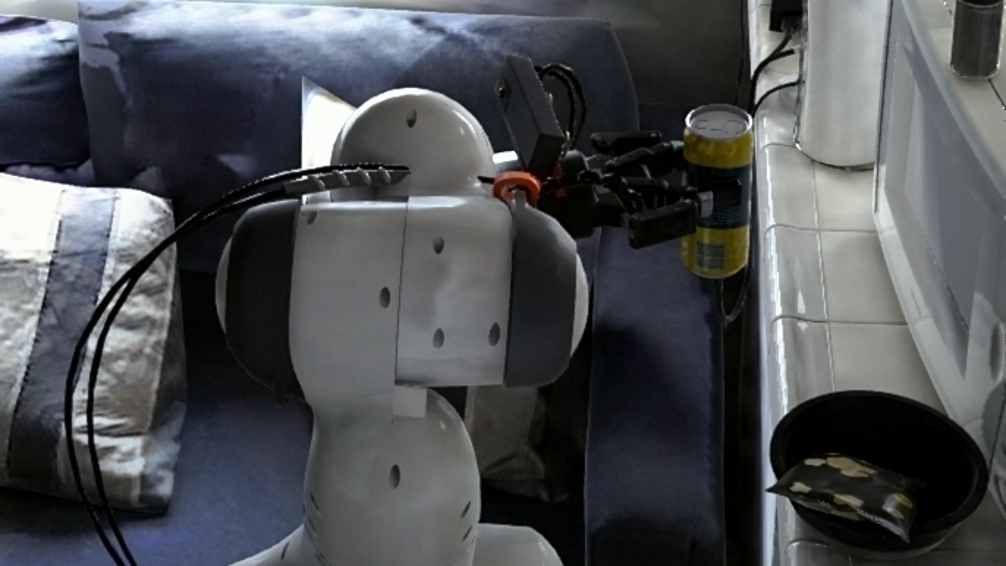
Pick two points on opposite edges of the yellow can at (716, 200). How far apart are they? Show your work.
Actual size ≈ 15.0 cm
Edges: (715, 278), (719, 104)
Size in pixels = √((719 − 715)² + (278 − 104)²) = 174 px
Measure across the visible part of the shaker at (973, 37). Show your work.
Actual size ≈ 4.2 cm
Edges: (950, 36), (1001, 40)
Size in pixels = √((1001 − 950)² + (40 − 36)²) = 51 px
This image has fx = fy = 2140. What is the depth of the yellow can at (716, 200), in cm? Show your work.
Distance from the camera = focal length × actual size ÷ size in pixels = 2140 × 15.0 ÷ 174 = 184.5 cm
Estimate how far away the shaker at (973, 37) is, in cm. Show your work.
Distance from the camera = focal length × actual size ÷ size in pixels = 2140 × 4.2 ÷ 51 = 176.2 cm
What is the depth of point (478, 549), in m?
1.472
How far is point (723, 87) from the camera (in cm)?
309.2
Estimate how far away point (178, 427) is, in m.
2.629
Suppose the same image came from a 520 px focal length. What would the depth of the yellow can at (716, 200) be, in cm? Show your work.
Distance from the camera = focal length × actual size ÷ size in pixels = 520 × 15.0 ÷ 174 = 44.8 cm
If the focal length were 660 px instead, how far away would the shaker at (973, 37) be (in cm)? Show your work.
Distance from the camera = focal length × actual size ÷ size in pixels = 660 × 4.2 ÷ 51 = 54.4 cm
